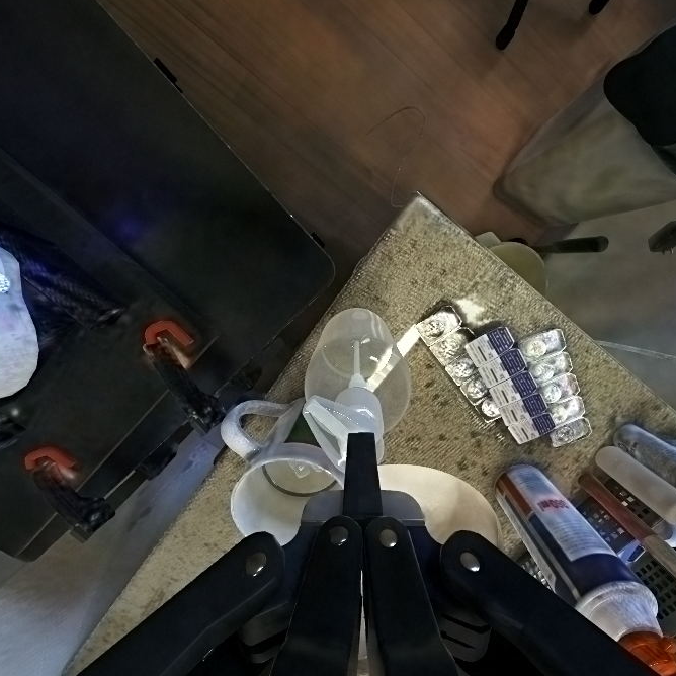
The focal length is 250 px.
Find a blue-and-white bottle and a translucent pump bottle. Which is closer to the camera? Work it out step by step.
Blue-and-white bottle: pixel (564, 551), depth ≈ 22.0 cm
Translucent pump bottle: pixel (371, 358), depth ≈ 14.5 cm
Compare the depths: 14.5 < 22.0
Closer to the camera: translucent pump bottle
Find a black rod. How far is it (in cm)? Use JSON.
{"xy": [572, 245], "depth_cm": 74.9}
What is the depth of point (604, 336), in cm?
60.0
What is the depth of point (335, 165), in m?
1.02
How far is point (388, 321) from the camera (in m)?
0.27
